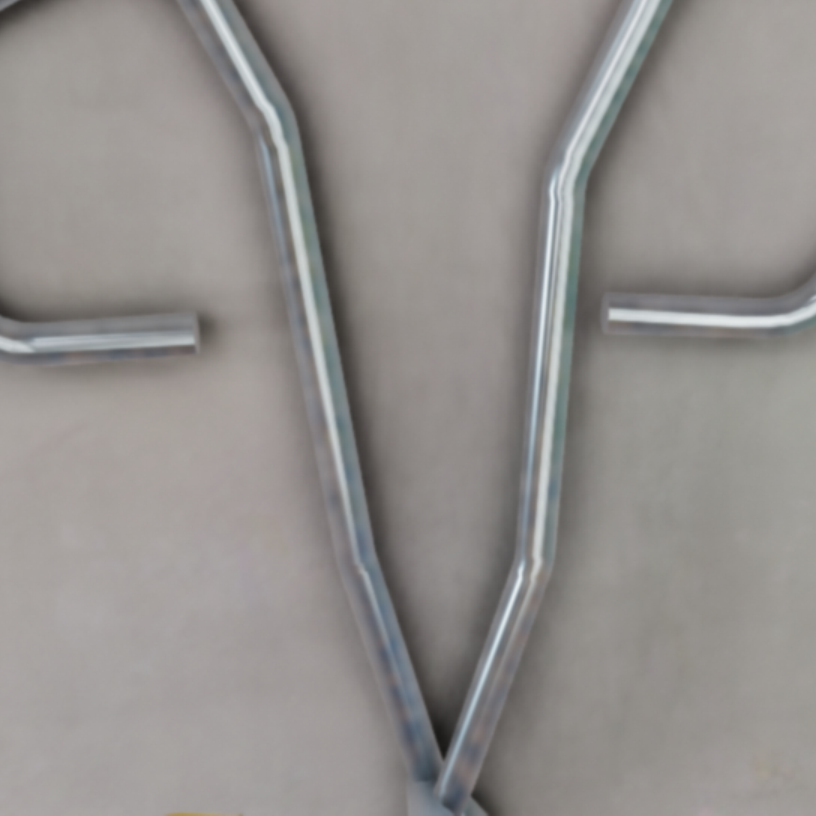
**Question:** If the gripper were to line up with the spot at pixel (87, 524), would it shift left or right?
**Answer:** The lateral correction needed for the spot at pixel (87, 524) is to the left.

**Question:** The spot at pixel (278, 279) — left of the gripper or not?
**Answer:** Yep

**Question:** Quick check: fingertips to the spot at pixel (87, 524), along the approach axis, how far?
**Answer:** The forward offset of the spot at pixel (87, 524) from the gripper's fingertips along the approach axis is 5.8 centimeters.

